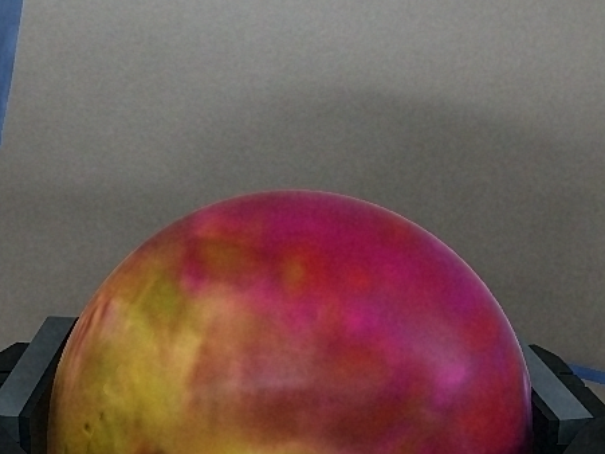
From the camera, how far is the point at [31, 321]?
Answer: 27.8 centimetres
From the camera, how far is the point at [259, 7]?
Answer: 25.5 centimetres
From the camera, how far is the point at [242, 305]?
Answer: 14.3 centimetres
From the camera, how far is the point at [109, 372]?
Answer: 14.7 centimetres
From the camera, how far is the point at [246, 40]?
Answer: 25.8 centimetres
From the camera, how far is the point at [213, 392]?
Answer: 14.1 centimetres
